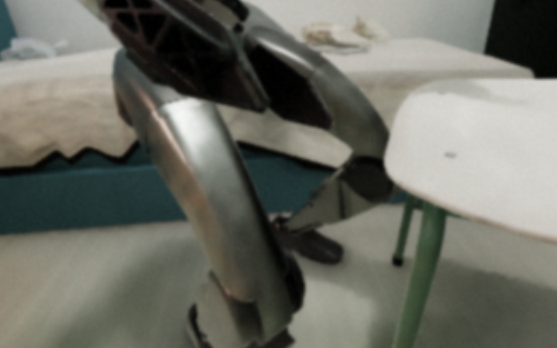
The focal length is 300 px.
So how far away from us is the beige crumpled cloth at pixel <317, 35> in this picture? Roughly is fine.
Around 1.09 m

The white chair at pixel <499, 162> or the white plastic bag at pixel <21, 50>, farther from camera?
The white plastic bag

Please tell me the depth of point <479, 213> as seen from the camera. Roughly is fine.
Around 0.21 m

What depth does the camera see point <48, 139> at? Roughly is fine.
Around 0.77 m

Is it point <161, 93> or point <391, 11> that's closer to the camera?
Point <161, 93>

